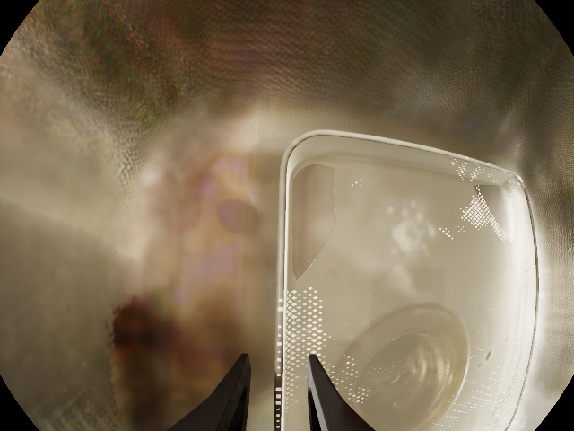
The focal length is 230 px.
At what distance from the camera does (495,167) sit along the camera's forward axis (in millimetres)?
123

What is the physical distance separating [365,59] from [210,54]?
0.079m

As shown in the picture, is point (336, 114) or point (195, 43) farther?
point (336, 114)

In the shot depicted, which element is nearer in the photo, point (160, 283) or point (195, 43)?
point (195, 43)

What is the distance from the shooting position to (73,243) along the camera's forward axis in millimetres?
61

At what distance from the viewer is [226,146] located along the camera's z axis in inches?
5.14

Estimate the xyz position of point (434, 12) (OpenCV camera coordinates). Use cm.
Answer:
(6.9, -9.5, 5.8)

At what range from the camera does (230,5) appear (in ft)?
0.211

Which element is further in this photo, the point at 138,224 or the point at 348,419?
the point at 138,224

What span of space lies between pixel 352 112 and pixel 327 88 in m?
0.025

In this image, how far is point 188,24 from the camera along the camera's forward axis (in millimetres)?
68

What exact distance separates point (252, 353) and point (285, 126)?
0.435 feet

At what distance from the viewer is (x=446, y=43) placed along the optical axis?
74mm

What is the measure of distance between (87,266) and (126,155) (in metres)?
0.059

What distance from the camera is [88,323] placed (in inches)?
2.46

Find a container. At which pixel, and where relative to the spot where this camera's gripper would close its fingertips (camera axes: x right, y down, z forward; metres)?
[381, 316], offset (0.059, -0.009, 0.025)

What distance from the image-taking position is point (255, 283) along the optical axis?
11.4cm

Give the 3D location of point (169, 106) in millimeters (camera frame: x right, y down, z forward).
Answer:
(-66, -61, 104)
